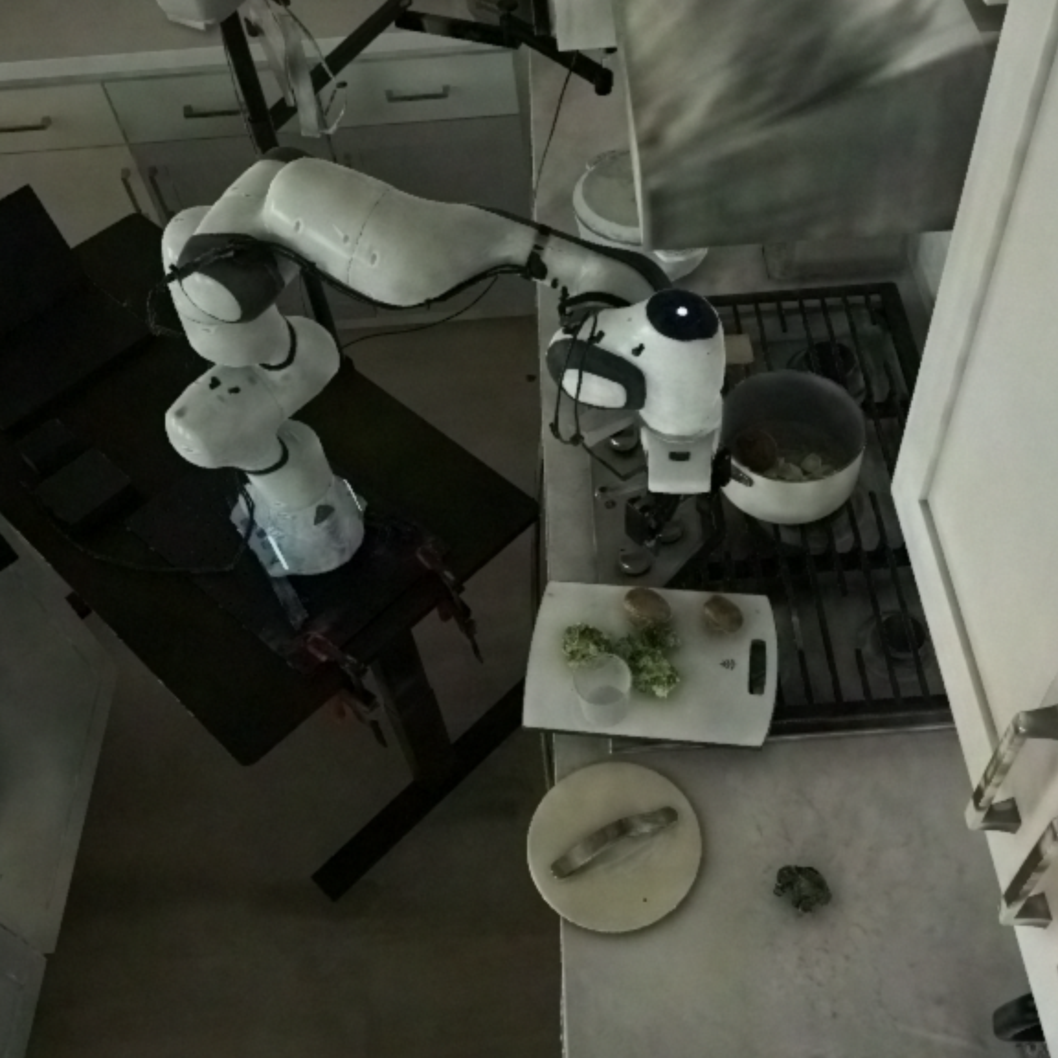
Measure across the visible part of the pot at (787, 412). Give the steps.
Real span ≈ 21.9 cm
Edges: (793, 369), (793, 523)
Span in the image = 523 − 369 = 154 px
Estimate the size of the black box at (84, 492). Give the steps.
Real span ≈ 12.2 cm
Edges: (55, 514), (118, 468)
Span in the image = √((118 − 55)² + (514 − 468)²) = 78 px
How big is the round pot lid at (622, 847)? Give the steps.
Real span ≈ 20.0 cm
Edges: (527, 847), (701, 847)
Span in the image = 701 − 527 = 174 px
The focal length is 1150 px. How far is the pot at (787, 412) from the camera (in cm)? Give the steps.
Depth = focal length × real span ÷ span in the image = 1150 × 21.9 ÷ 154 = 163.5 cm
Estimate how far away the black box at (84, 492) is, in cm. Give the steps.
Depth = focal length × real span ÷ span in the image = 1150 × 12.2 ÷ 78 = 179.9 cm
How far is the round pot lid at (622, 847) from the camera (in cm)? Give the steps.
Depth = focal length × real span ÷ span in the image = 1150 × 20.0 ÷ 174 = 132.2 cm
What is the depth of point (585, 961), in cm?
125.7
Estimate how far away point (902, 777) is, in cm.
137.1
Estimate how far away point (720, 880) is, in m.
1.305
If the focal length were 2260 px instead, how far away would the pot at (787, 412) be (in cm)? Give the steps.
Depth = focal length × real span ÷ span in the image = 2260 × 21.9 ÷ 154 = 321.4 cm
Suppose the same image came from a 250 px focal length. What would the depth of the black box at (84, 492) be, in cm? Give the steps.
Depth = focal length × real span ÷ span in the image = 250 × 12.2 ÷ 78 = 39.1 cm
